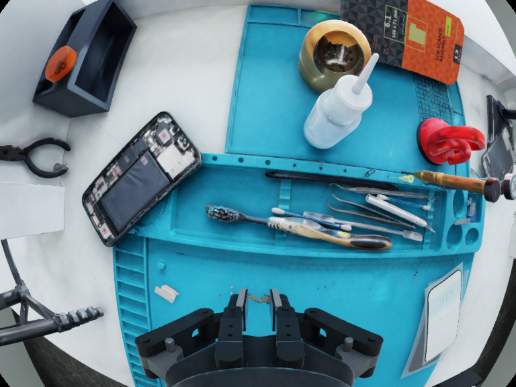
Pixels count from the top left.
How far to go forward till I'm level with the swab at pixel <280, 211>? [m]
0.027
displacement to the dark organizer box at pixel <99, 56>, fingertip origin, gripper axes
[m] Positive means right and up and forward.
[-0.222, 0.284, 0.021]
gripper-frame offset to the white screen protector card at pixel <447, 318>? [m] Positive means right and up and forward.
[0.264, -0.082, 0.021]
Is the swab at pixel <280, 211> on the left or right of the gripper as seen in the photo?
right
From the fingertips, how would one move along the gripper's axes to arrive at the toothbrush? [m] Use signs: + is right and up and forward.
[0.051, 0.059, 0.019]
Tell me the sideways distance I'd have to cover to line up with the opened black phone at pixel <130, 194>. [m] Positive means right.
-0.127
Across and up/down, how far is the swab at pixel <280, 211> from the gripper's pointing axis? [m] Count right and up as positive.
[0.020, 0.077]
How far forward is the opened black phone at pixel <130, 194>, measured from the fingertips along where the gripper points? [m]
0.019
